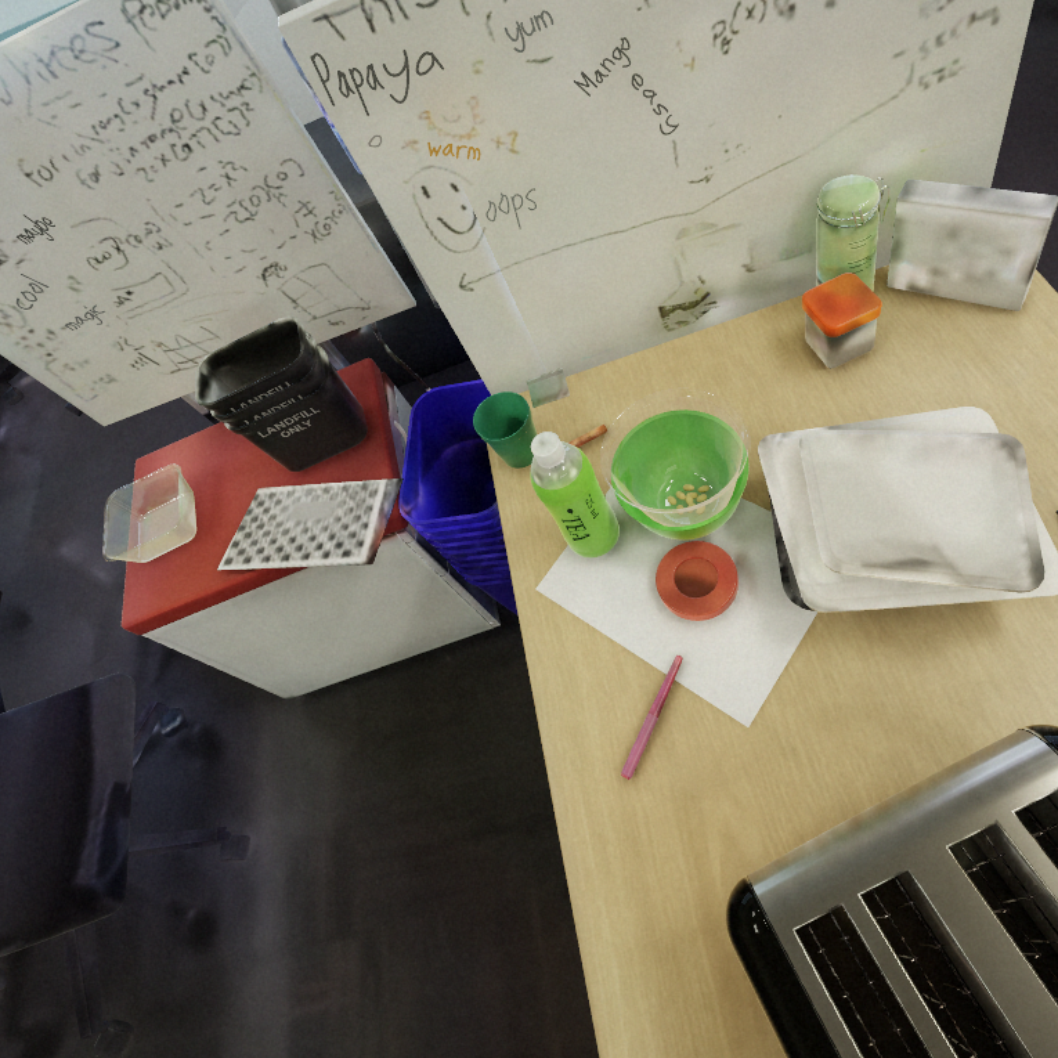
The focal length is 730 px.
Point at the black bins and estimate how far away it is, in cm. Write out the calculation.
Location: (298, 422)
Opposite edges: (236, 340), (319, 463)
Span in the image = √((319 - 236)² + (463 - 340)²) = 148 px
Actual span ≈ 25.9 cm
Depth = focal length · actual span / span in the image = 730 · 25.9 / 148 = 127.8 cm
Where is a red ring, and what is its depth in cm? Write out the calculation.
Location: (712, 578)
Opposite edges: (655, 580), (738, 580)
Span in the image = 738 - 655 = 83 px
Actual span ≈ 9.0 cm
Depth = focal length · actual span / span in the image = 730 · 9.0 / 83 = 79.2 cm
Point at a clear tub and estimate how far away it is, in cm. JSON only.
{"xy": [159, 522], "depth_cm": 140.3}
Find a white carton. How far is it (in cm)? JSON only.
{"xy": [941, 244], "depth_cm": 85.8}
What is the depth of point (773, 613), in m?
0.780
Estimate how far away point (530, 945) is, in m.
1.344
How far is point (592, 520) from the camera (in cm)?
81.0
